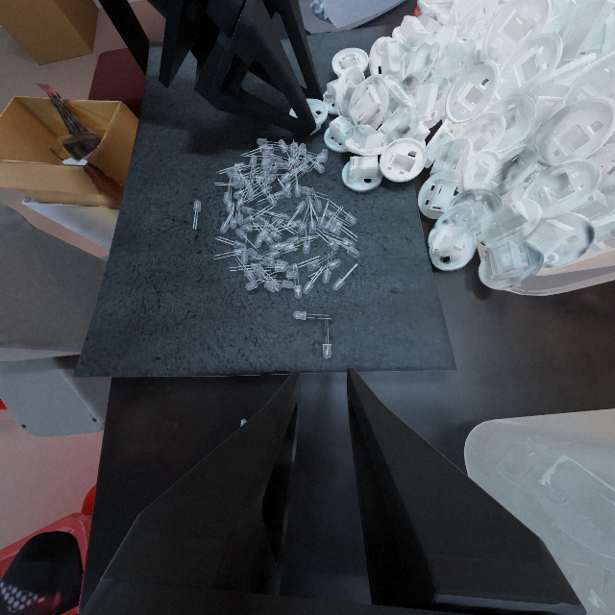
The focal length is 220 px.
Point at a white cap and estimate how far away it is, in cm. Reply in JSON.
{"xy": [369, 89], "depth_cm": 16.2}
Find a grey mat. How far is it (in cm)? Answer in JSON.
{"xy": [192, 325], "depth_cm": 15.8}
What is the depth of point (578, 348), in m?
0.145
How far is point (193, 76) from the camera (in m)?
0.225
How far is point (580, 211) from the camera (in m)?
0.134
